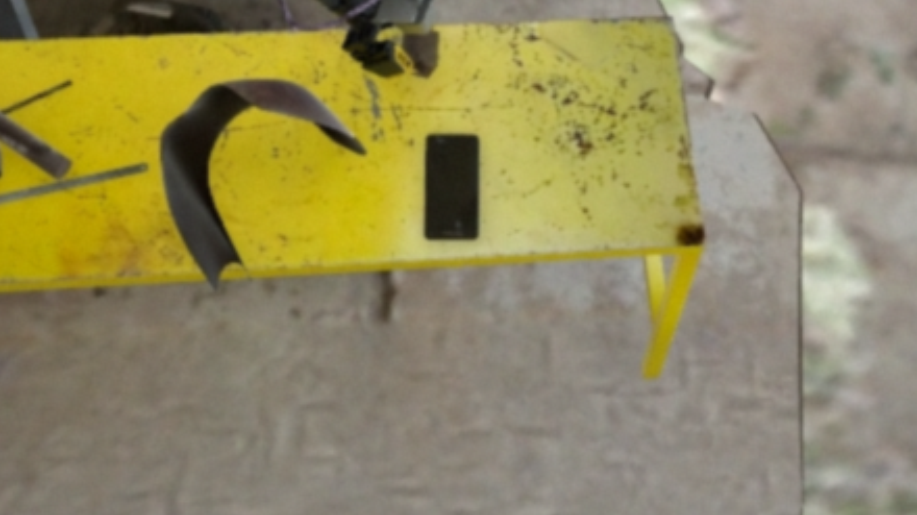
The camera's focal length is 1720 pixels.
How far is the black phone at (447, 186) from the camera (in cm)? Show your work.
True size ≈ 6.9 cm
Endpoints: (425, 186), (478, 186)
Size in the image = 478 − 425 = 53 px
Distance = focal length × true size ÷ size in the image = 1720 × 6.9 ÷ 53 = 223.9 cm
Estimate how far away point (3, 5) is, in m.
2.596
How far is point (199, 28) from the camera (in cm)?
285.1
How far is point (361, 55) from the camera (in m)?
2.253
